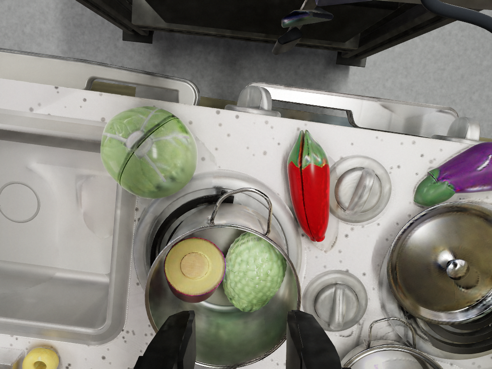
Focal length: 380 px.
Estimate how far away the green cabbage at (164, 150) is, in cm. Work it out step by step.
Actual size ≈ 4.9 cm
Edge pixels: (123, 169), (194, 138)
Size in the image = sqrt((194 - 123)^2 + (169 - 138)^2) = 77 px
Depth = focal length * actual size / size in the image = 380 * 4.9 / 77 = 24.2 cm
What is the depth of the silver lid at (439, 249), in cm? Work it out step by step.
Actual size ≈ 9.4 cm
Edge pixels: (439, 204), (439, 324)
Size in the image = 324 - 204 = 120 px
Depth = focal length * actual size / size in the image = 380 * 9.4 / 120 = 29.8 cm
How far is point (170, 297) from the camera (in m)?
0.270
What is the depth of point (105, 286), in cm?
37.6
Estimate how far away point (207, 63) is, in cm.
79.7
